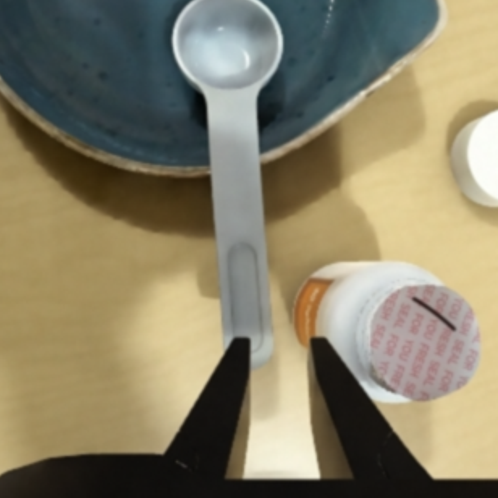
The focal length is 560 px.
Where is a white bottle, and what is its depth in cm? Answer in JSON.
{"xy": [430, 346], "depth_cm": 17.6}
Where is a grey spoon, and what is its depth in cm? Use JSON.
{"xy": [228, 36], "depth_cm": 24.3}
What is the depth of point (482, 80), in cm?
27.6
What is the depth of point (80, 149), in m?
0.21
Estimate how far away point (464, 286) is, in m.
0.27
